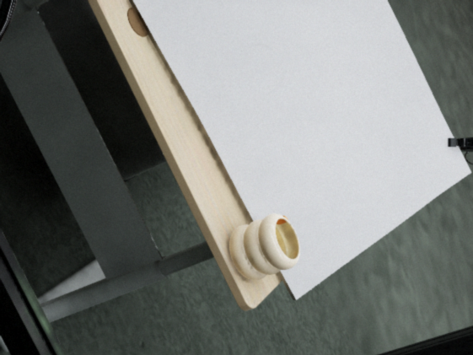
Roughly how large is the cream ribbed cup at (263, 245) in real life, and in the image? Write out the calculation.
True size ≈ 10.2 cm
Endpoints: (254, 221), (275, 273)
Size in pixels = sqrt((275 - 254)^2 + (273 - 221)^2) = 56 px
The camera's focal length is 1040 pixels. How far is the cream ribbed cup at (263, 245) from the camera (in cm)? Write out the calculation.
Distance from the camera = focal length * true size / size in pixels = 1040 * 10.2 / 56 = 189.4 cm
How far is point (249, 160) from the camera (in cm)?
194.8
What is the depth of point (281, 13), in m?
2.00
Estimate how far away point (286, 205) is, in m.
1.99
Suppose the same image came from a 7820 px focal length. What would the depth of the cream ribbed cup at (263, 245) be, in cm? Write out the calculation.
Distance from the camera = focal length * true size / size in pixels = 7820 * 10.2 / 56 = 1424.4 cm
